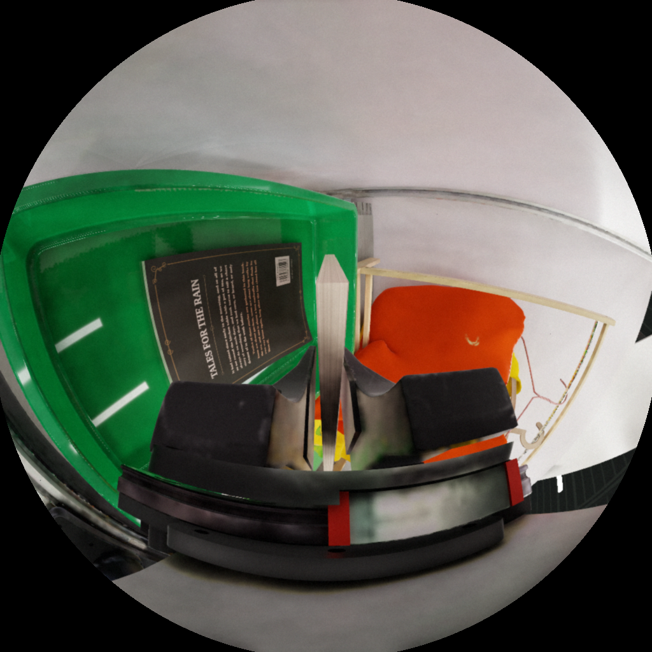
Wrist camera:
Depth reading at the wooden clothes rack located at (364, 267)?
0.470 meters

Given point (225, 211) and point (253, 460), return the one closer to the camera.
point (253, 460)

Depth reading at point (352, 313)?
0.354 meters

